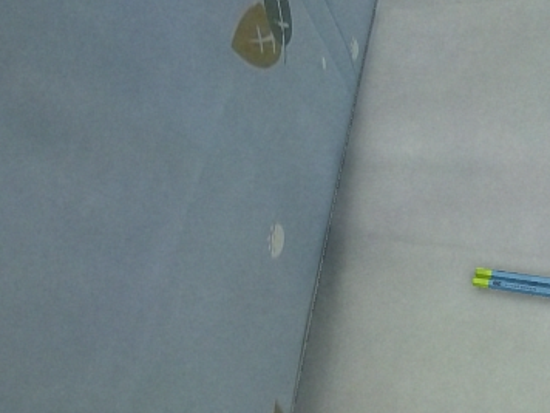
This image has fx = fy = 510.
Operator: Please tell me the depth of the point at (502, 126) as seen from the camera.
(A) 32 in (B) 16 in
Robot: B
Operator: Please tell me the depth of the point at (433, 44) as seen from the camera.
(A) 19 in (B) 10 in
Robot: A
Operator: Please tell me the depth of the point at (515, 385) as seen from the camera.
(A) 23 in (B) 13 in
Robot: B
Operator: Please tell me the depth of the point at (422, 229) as seen from the camera.
(A) 25 in (B) 16 in (C) 10 in
Robot: B
Operator: Please tell me the depth of the point at (427, 364) as seen from the camera.
(A) 14 in (B) 25 in
Robot: A
Operator: Please tell me the depth of the point at (479, 342) as seen from the camera.
(A) 7 in (B) 14 in (C) 3 in (D) 2 in
Robot: B
